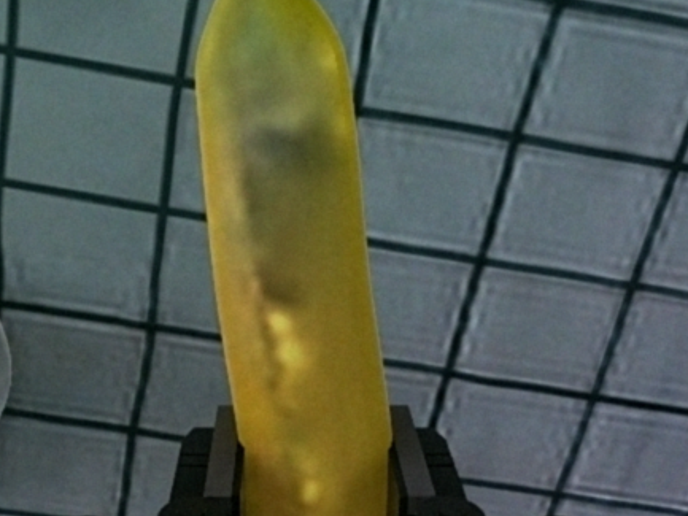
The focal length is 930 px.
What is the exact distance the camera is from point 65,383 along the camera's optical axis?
28.6 cm

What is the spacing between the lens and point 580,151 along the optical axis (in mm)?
272

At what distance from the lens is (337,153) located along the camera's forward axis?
0.525ft

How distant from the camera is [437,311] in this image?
287 millimetres

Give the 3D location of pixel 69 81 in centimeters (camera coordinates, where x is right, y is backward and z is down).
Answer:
(-7.6, -25.4, -4.8)

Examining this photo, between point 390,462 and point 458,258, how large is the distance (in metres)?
0.111

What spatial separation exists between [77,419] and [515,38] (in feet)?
0.574

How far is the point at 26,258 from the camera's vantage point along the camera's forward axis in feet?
0.888

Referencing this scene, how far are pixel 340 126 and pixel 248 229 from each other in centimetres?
2.4

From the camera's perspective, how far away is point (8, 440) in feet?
0.955

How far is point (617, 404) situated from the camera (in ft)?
0.993

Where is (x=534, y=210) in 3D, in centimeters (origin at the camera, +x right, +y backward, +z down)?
(5.5, -27.7, -1.4)

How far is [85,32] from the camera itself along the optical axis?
25.0 cm

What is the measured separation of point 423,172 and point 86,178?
0.097 meters

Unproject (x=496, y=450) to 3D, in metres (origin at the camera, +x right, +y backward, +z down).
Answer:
(0.049, -0.306, 0.063)

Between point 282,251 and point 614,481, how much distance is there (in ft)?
0.650

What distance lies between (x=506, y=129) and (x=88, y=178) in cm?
12.0

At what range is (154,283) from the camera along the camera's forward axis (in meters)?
0.277
